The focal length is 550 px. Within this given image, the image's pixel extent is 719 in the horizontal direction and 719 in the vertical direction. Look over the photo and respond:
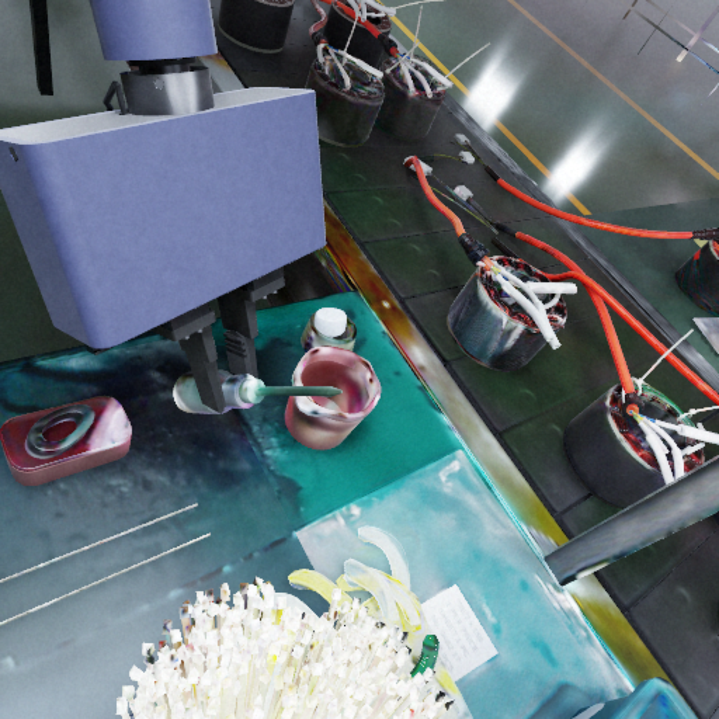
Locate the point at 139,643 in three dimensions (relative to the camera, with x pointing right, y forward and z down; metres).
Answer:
(-0.146, 0.364, 0.189)

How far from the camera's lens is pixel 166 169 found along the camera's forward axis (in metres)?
0.226

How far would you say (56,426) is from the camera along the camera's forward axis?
398mm

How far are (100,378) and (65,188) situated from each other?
12.02 inches

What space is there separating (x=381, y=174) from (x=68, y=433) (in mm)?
602

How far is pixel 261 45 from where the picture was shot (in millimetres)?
925

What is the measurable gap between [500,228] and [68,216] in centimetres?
73.5

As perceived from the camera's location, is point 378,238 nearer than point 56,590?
No

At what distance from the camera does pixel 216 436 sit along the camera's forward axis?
1.555 feet

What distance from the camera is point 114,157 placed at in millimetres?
207

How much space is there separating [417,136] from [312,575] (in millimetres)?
750

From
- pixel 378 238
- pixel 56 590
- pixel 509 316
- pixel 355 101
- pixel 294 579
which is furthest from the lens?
pixel 355 101

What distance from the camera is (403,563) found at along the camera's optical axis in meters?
0.462

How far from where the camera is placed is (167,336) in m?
0.264

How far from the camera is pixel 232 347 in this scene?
0.322m

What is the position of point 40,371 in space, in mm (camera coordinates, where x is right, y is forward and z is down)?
(-265, 454, 10)

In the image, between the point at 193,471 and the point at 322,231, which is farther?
the point at 193,471
